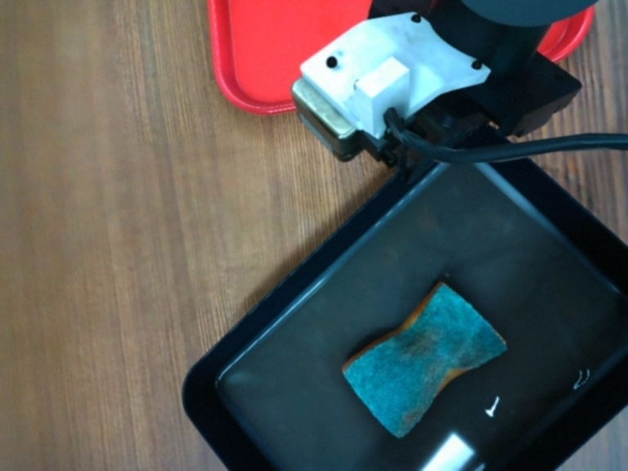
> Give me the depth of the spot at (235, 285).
That's 0.427 m.
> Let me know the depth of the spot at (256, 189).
I'd estimate 0.434 m.
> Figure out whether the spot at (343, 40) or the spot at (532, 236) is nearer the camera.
The spot at (343, 40) is in front.
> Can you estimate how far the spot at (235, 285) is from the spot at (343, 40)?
approx 0.241 m
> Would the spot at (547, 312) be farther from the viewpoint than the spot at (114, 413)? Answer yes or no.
no
